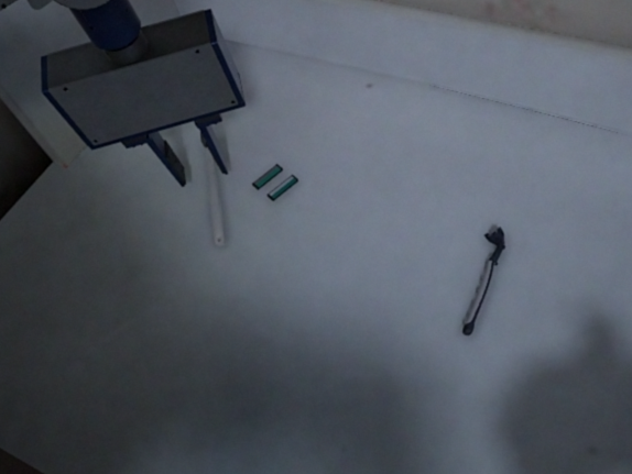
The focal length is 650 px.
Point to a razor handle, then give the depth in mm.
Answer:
(471, 320), 586 mm

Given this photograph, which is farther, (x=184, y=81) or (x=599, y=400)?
(x=184, y=81)

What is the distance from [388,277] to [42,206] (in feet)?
1.416

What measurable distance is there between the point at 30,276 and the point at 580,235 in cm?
58.9

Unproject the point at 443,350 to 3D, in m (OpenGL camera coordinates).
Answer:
(0.118, -0.105, -0.587)

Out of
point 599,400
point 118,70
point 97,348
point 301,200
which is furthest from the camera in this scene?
point 301,200

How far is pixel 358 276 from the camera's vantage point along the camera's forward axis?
652mm

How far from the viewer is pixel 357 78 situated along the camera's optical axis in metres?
0.812

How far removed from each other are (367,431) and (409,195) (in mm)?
260

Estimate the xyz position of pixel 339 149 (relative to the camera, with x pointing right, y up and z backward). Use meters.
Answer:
(0.029, 0.101, -0.753)

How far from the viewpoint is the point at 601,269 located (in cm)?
59.5

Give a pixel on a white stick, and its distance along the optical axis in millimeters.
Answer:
[214, 193], 744 millimeters

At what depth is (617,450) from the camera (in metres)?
0.504

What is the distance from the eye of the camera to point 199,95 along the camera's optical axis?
0.612 metres

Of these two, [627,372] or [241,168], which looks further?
[241,168]

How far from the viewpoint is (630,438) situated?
0.506m

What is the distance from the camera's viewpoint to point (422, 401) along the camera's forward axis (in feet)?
1.852

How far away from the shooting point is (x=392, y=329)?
0.611 metres

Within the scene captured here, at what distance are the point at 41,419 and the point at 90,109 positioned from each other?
0.976 ft
